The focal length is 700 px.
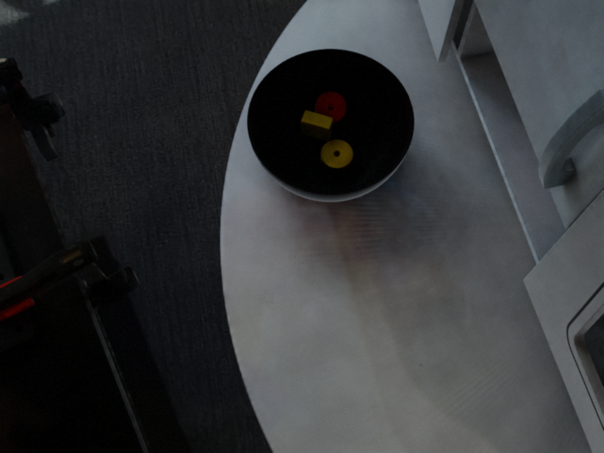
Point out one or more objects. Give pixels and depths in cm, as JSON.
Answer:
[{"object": "red disc", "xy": [328, 100], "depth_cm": 77.9}, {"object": "black bowl", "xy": [364, 126], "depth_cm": 78.9}, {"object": "yellow disc", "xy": [341, 163], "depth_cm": 75.7}, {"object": "yellow block", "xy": [311, 127], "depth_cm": 76.4}]

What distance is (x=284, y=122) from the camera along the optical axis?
786 millimetres

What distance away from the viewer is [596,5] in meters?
0.441

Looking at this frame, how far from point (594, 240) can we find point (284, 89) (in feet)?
1.282

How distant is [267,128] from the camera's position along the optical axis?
30.29 inches

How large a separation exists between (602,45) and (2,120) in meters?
0.540

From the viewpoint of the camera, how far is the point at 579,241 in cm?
52.4

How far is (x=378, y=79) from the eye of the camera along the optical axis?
76.1cm

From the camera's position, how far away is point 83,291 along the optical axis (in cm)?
63.4

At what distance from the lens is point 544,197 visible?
675 mm

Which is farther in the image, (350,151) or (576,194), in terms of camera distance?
(350,151)

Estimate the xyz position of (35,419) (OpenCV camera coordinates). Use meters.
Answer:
(-0.221, 0.160, 0.583)

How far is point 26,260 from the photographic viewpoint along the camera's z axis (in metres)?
0.633

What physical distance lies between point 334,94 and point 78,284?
0.343 metres

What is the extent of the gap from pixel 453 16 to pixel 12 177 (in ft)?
1.466

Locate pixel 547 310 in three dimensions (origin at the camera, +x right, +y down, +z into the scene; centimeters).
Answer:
(21.5, 7.4, 61.6)

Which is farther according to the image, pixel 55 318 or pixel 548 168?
pixel 55 318

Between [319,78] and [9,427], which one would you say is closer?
[9,427]
